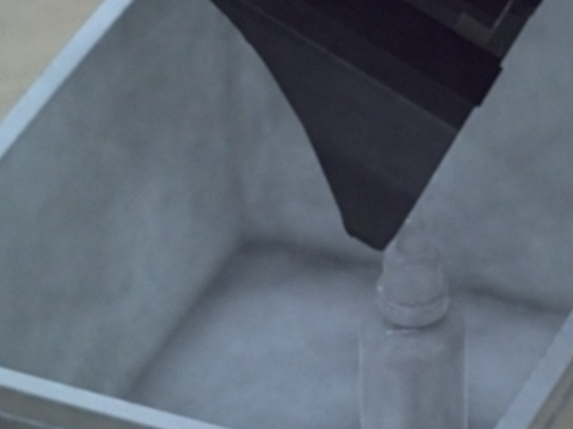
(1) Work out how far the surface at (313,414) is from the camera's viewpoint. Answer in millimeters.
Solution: 1199 mm
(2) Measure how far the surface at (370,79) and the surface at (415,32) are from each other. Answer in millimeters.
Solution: 17 mm
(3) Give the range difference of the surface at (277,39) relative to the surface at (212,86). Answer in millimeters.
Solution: -164 mm
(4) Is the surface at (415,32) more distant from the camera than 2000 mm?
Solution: no
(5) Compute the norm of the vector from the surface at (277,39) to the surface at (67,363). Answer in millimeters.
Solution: 152 mm
